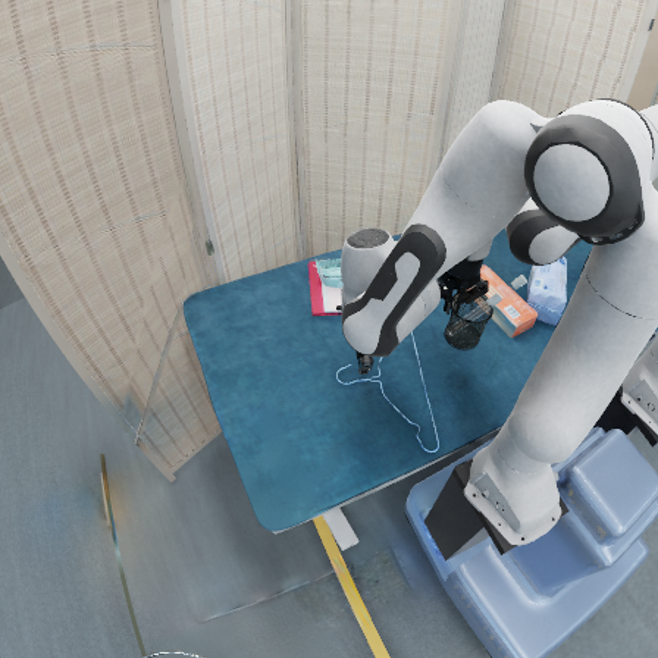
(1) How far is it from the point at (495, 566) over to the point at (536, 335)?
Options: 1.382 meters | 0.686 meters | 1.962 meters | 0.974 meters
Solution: 0.686 meters
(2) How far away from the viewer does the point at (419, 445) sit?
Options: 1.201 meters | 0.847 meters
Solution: 0.847 meters
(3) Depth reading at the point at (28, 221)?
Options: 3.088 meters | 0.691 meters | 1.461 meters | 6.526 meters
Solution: 0.691 meters
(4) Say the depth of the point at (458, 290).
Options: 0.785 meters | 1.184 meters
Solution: 0.785 meters
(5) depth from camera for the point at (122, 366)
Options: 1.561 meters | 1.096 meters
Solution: 1.096 meters
